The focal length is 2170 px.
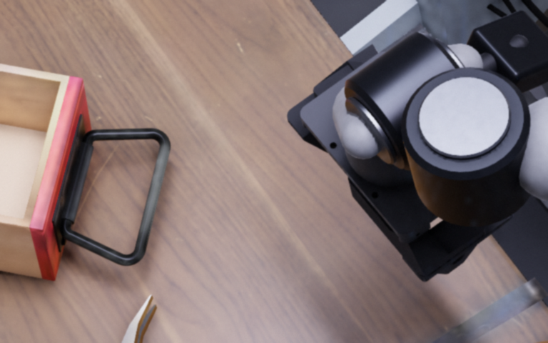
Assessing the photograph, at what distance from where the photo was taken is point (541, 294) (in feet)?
4.797

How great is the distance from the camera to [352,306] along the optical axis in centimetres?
147.3

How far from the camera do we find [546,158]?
106.0cm

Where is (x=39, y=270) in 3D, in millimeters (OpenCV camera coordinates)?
(-161, 68, 1490)

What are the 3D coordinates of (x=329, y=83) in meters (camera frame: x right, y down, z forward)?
(0.033, -0.052, 1.287)

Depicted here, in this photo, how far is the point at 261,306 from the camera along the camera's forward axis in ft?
4.855

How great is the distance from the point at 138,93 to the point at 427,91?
1.676 ft

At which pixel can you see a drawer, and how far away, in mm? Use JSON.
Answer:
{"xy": [39, 179], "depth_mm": 1438}

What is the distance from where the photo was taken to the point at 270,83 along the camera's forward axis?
1.554m

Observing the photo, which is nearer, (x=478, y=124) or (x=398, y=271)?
(x=478, y=124)

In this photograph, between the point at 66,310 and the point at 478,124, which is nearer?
the point at 478,124

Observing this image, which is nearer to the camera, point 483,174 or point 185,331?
point 483,174

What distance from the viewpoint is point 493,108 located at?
106.5 centimetres

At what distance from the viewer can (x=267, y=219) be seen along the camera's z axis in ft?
4.946

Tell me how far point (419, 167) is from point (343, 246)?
428 mm

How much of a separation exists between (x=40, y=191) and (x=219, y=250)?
14.1 centimetres

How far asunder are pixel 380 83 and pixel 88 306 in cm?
44.1

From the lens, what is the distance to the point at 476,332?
1.455m
